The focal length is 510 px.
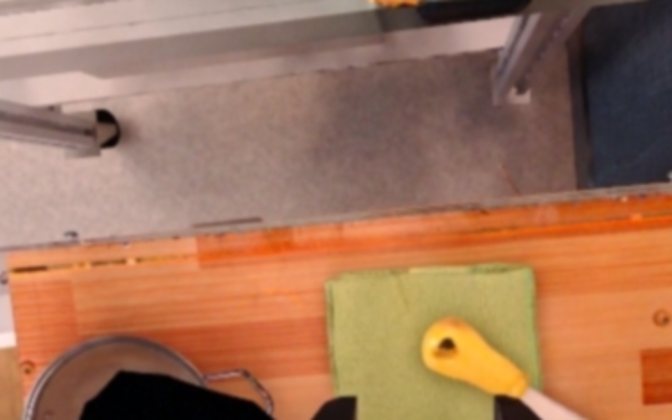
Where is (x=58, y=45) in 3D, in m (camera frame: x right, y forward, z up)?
(-0.143, 0.305, 0.086)

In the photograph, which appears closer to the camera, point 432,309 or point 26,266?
point 432,309

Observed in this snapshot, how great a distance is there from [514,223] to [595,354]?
0.261 ft

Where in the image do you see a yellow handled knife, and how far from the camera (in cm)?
(504, 381), 23.5 cm

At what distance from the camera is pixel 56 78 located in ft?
2.310

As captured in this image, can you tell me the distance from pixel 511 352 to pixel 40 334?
0.812 feet

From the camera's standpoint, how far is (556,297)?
0.805 feet

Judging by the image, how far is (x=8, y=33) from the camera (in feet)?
1.019

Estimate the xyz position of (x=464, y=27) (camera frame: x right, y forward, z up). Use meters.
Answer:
(0.156, 0.602, 0.217)

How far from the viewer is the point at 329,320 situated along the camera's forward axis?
0.261m

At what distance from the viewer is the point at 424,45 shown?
612 millimetres

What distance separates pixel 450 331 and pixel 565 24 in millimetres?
306

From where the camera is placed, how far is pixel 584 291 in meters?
0.242

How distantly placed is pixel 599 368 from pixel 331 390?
13.9 centimetres

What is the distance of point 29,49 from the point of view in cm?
30.8

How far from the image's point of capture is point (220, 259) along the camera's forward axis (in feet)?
0.919
